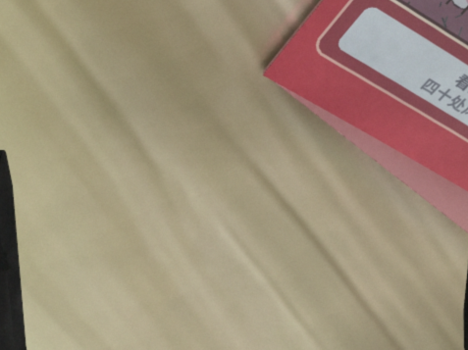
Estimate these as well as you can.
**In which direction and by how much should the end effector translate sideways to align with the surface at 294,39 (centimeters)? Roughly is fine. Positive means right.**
+2

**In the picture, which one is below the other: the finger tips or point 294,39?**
the finger tips

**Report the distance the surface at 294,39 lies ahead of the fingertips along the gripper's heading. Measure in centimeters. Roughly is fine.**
16

